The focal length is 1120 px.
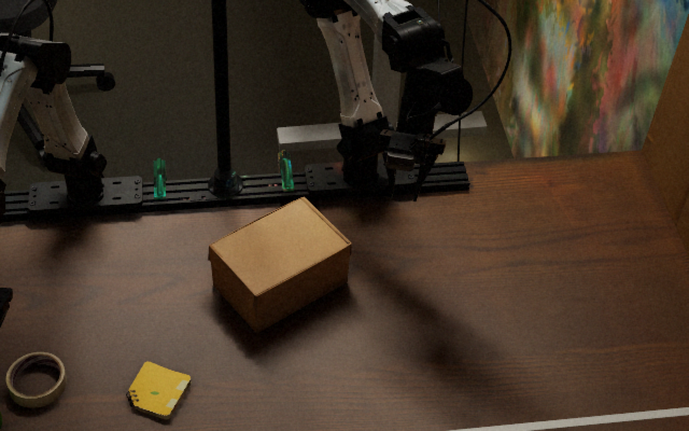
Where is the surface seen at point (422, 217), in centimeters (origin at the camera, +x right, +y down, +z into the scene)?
(14.2, 0.3, 204.4)

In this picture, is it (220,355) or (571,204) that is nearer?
(220,355)

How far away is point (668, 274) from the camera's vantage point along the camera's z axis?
1.965m

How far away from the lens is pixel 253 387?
1772mm

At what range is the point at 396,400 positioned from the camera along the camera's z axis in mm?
1763

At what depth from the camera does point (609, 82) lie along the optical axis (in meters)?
2.455

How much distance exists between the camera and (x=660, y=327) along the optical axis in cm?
188.2

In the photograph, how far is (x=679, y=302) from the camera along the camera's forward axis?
6.302 feet

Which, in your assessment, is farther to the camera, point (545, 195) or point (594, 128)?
point (594, 128)

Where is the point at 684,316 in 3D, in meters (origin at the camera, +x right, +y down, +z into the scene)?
(0.574, 0.170, 1.900)

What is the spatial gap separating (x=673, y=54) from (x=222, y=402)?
1062 millimetres

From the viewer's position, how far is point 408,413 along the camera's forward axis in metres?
1.747

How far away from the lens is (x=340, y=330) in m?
1.857

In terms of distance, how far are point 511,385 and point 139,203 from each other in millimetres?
730

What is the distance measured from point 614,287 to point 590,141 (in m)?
0.738

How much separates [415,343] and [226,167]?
48.0 cm

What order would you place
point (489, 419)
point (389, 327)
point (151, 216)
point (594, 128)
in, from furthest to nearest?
point (594, 128)
point (151, 216)
point (389, 327)
point (489, 419)
